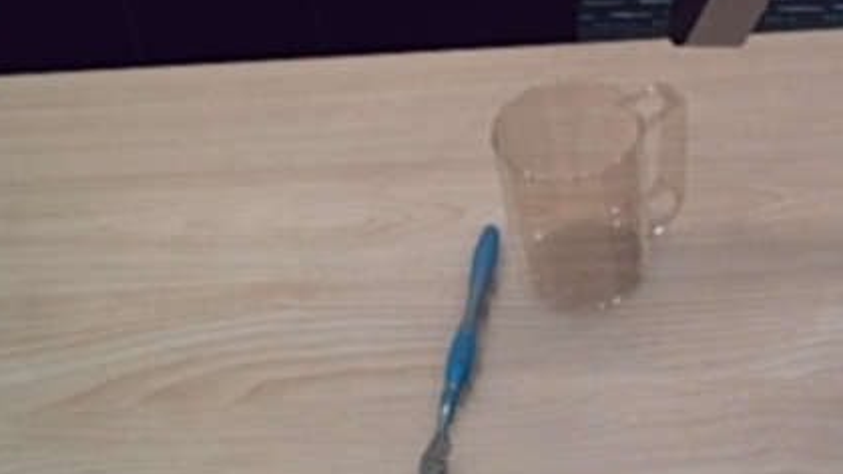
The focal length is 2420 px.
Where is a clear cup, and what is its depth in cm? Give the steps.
Position in the image: (587, 165)
Edges: (589, 78), (589, 313)
Size in the image = 313 - 78 = 235 px
Physical size: about 12.2 cm
Distance = focal length * physical size / size in the image = 2420 * 12.2 / 235 = 125.6 cm
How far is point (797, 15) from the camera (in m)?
2.414
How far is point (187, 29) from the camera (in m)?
1.860
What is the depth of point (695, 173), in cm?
133.7
